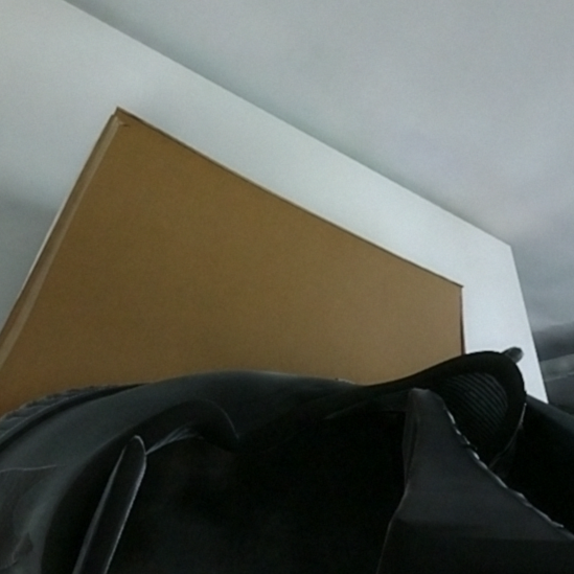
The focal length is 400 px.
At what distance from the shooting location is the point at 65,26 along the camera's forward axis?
416 mm

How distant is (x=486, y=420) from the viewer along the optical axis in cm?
11.4

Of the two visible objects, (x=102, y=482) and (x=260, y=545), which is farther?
(x=260, y=545)

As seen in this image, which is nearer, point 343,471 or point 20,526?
point 20,526

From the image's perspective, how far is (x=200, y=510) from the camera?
0.429 ft

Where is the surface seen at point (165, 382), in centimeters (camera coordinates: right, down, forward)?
(-3.2, 2.6, 11.0)

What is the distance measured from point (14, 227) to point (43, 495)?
318 mm

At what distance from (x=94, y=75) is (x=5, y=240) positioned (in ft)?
0.659

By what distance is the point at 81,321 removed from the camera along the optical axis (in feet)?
0.658

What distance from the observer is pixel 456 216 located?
2.184ft

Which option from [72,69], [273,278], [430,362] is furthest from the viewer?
[72,69]

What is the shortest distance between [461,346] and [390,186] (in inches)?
12.99

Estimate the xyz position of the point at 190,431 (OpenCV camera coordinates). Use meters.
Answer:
(-0.017, 0.027, 0.075)

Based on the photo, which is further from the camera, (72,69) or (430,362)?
(72,69)

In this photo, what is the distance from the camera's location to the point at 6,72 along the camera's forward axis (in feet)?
1.206

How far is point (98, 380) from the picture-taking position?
0.195 metres

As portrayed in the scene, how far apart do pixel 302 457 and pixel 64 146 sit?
0.348 meters

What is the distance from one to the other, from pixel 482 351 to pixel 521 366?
596 mm

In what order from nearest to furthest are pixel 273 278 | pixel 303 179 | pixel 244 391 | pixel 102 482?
pixel 102 482
pixel 244 391
pixel 273 278
pixel 303 179

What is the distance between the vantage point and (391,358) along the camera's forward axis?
300 millimetres

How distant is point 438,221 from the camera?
632mm

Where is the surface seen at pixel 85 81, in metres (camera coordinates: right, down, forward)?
(-0.194, -0.201, 0.404)

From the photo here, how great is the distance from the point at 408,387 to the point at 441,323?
243mm
